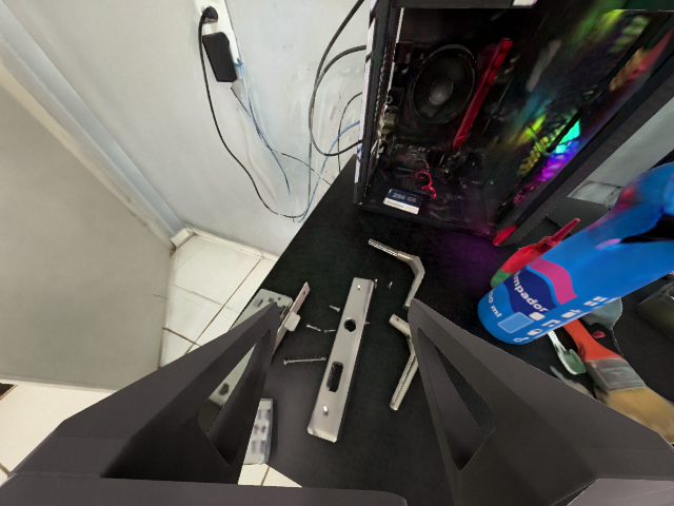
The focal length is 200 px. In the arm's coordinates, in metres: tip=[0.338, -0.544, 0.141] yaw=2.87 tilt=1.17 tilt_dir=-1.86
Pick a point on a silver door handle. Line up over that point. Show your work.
Silver door handle: at (418, 272)
Going straight down, the gripper lands at: (338, 361)
Offset right in the picture ≈ 0.116 m
Offset up in the picture ≈ 0.120 m
Picture right, in the arm's axes = (cos(yaw), sin(yaw)) = (cos(2.87), sin(2.87)) = (-0.963, 0.268)
Picture up, in the arm's axes = (-sin(yaw), cos(yaw)) = (-0.268, -0.963)
Move = offset right * picture right + offset up * picture up = 0.116 * (-0.963, 0.268) + 0.120 * (-0.268, -0.963) = (-0.144, -0.084) m
Target = tip + move = (0.338, -0.544) + (-0.144, -0.084) = (0.194, -0.628) m
Length of the move = sqrt((-0.144)^2 + (-0.084)^2) = 0.167 m
Lined up before the move (within 0.02 m)? 0.167 >= 0.02, so no
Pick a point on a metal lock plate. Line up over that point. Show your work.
Metal lock plate: at (328, 428)
Going straight down, the gripper lands at: (338, 361)
Offset right in the picture ≈ -0.010 m
Offset up in the picture ≈ -0.059 m
Picture right, in the arm's axes = (cos(yaw), sin(yaw)) = (cos(2.87), sin(2.87)) = (-0.963, 0.268)
Picture up, in the arm's axes = (-sin(yaw), cos(yaw)) = (-0.268, -0.963)
Move = offset right * picture right + offset up * picture up = -0.010 * (-0.963, 0.268) + (-0.059) * (-0.268, -0.963) = (0.025, 0.054) m
Target = tip + move = (0.338, -0.544) + (0.025, 0.054) = (0.363, -0.490) m
Length of the move = sqrt(0.025^2 + 0.054^2) = 0.060 m
Lined up before the move (within 0.02 m)? 0.060 >= 0.02, so no
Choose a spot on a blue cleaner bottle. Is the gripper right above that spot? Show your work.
Blue cleaner bottle: at (577, 263)
Going straight down, the gripper lands at: (338, 361)
Offset right in the picture ≈ 0.194 m
Offset up in the picture ≈ 0.055 m
Picture right, in the arm's axes = (cos(yaw), sin(yaw)) = (cos(2.87), sin(2.87)) = (-0.963, 0.268)
Picture up, in the arm's axes = (-sin(yaw), cos(yaw)) = (-0.268, -0.963)
Move = offset right * picture right + offset up * picture up = 0.194 * (-0.963, 0.268) + 0.055 * (-0.268, -0.963) = (-0.202, -0.001) m
Target = tip + move = (0.338, -0.544) + (-0.202, -0.001) = (0.136, -0.545) m
Length of the move = sqrt((-0.202)^2 + (-0.001)^2) = 0.202 m
Lined up (within 0.02 m)? 0.202 >= 0.02, so no
